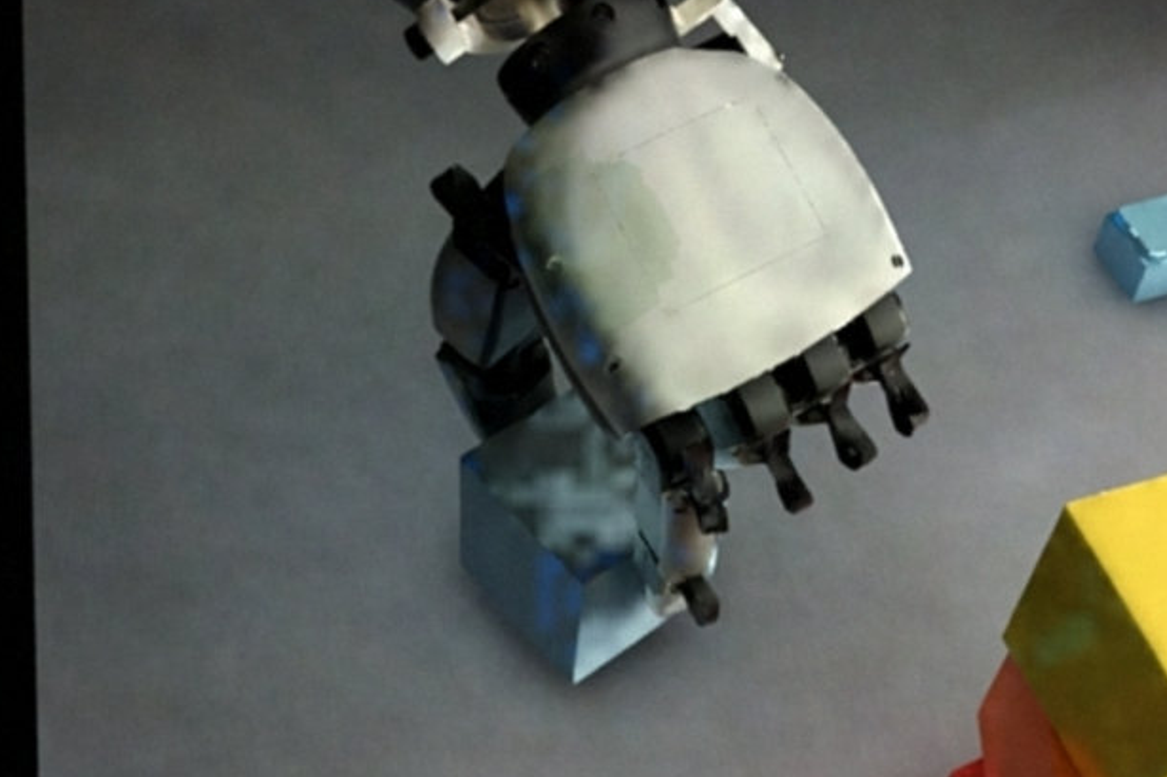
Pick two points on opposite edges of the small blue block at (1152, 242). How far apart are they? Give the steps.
True size ≈ 3.6 cm
Edges: (1142, 201), (1165, 294)
Size in pixels = √((1165 - 1142)² + (294 - 201)²) = 96 px
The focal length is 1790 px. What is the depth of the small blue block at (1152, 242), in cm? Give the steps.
Depth = focal length · true size / size in pixels = 1790 · 3.6 / 96 = 67.1 cm
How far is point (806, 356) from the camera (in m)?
0.46
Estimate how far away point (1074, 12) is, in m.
0.78
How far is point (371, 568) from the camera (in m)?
0.61
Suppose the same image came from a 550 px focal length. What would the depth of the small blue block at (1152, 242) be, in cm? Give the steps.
Depth = focal length · true size / size in pixels = 550 · 3.6 / 96 = 20.6 cm
